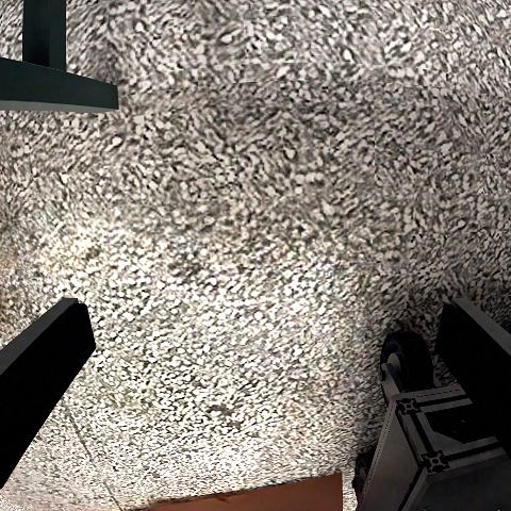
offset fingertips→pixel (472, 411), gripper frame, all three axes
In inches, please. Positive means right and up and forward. (10.8, -10.7, 8.9)
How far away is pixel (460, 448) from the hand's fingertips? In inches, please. 14.3
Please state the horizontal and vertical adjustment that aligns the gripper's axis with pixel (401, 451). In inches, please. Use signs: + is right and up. (6.2, -11.1)
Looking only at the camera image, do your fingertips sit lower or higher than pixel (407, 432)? higher
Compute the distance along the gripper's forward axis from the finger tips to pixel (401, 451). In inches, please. 7.3
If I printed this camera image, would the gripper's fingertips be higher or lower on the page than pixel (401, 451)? higher
